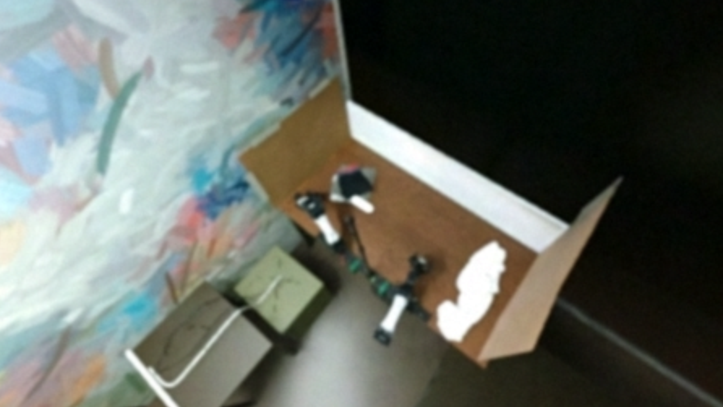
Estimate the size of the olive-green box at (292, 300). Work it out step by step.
True size ≈ 64.0 cm
Endpoints: (254, 266), (315, 320)
Apparent size = √((315 - 254)² + (320 - 266)²) = 81 px
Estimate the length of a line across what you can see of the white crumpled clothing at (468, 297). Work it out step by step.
True size ≈ 64.8 cm
Endpoints: (445, 335), (500, 249)
Apparent size = √((500 - 445)² + (335 - 249)²) = 102 px
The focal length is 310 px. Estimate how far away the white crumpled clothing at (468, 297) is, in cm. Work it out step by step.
Distance = focal length · true size / apparent size = 310 · 64.8 / 102 = 196.9 cm
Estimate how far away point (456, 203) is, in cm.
222.6
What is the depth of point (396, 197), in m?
2.249
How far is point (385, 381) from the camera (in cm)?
231.2
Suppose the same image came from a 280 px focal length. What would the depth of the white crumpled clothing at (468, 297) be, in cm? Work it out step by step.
Distance = focal length · true size / apparent size = 280 · 64.8 / 102 = 177.9 cm
